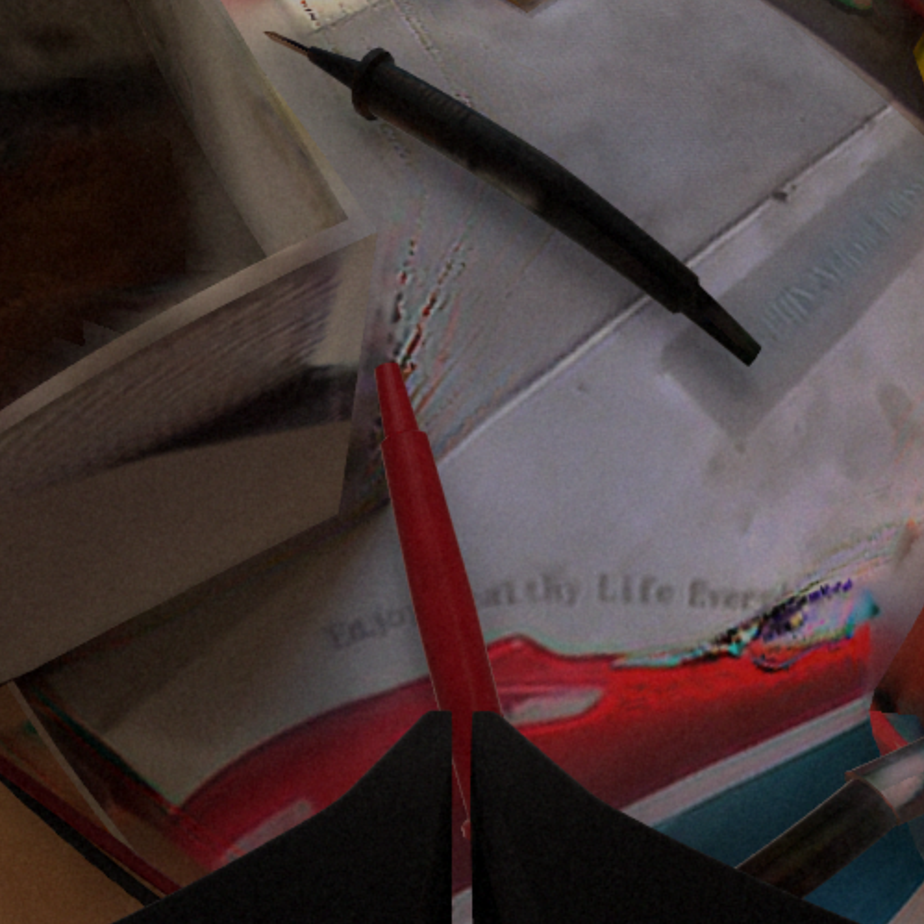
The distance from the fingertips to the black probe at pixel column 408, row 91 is 139 millimeters.
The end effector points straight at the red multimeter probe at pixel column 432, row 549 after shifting 5 millimeters left and 9 millimeters up.
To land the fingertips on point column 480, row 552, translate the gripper 5 millimeters right, 5 millimeters up and 57 millimeters forward.
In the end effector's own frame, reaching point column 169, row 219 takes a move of 34 millimeters left, 64 millimeters up and 8 millimeters forward.
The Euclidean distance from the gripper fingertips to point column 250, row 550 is 65 millimeters.
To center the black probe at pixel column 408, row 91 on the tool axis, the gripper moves 11 millimeters left and 104 millimeters up.
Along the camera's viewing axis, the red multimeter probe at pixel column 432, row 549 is 124 millimeters out.
